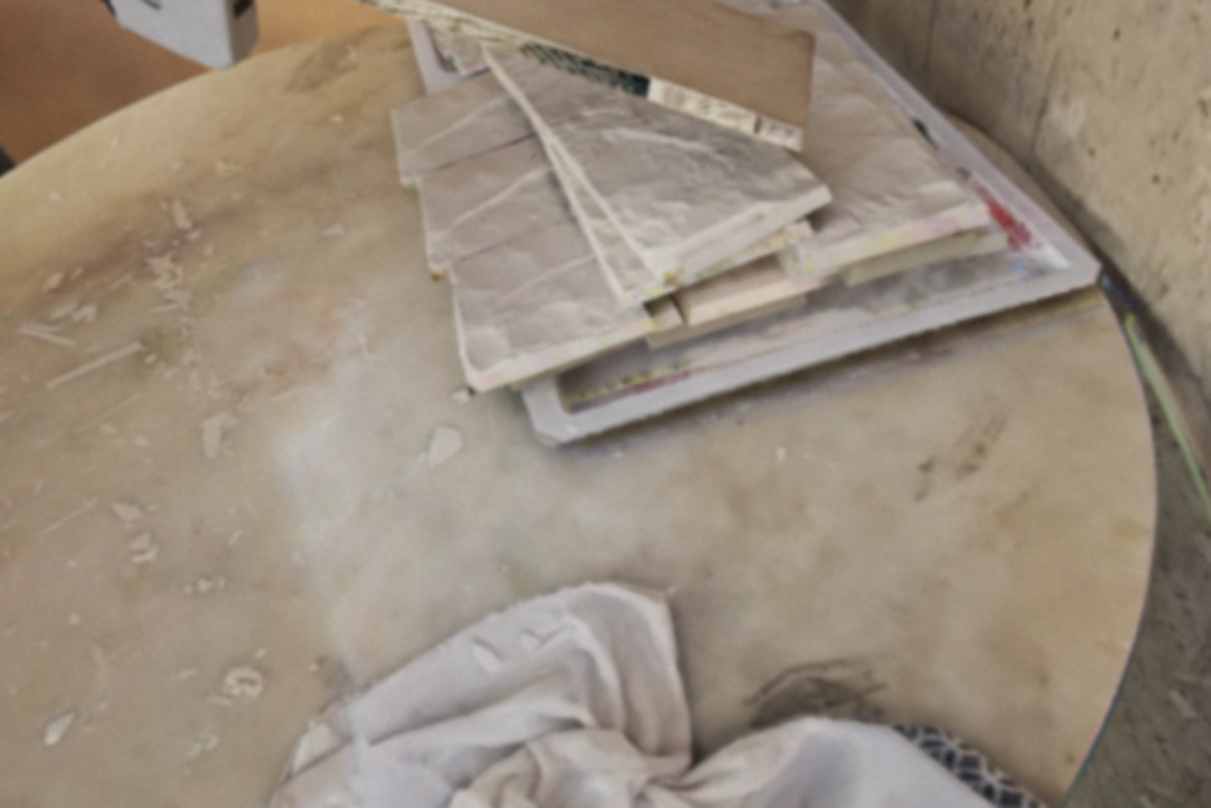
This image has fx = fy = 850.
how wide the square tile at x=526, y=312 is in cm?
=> 9.0 centimetres.
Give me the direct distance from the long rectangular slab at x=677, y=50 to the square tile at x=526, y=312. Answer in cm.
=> 15.8 centimetres.
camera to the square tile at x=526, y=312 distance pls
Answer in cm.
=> 47.7 centimetres.
